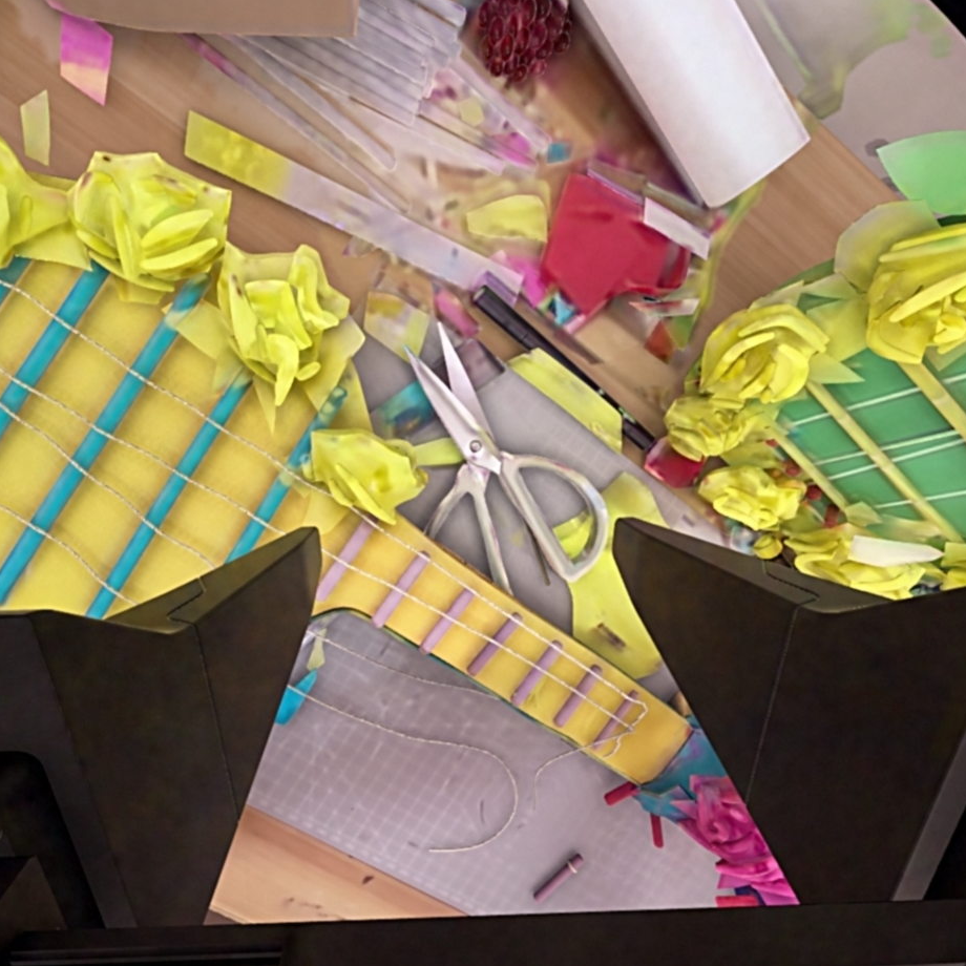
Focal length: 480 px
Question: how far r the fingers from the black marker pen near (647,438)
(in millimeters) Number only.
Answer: 206

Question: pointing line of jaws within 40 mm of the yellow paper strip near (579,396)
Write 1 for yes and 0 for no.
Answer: 0

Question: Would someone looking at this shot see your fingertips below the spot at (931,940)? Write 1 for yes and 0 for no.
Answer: 0

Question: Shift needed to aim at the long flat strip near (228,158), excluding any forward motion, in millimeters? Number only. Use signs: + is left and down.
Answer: (+111, -127)

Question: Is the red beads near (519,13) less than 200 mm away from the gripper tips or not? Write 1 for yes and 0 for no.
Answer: 0

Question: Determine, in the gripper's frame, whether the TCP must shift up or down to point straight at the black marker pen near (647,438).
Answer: down

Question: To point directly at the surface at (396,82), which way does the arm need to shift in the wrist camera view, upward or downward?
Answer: up

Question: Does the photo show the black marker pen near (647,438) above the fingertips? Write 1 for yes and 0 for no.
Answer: 1

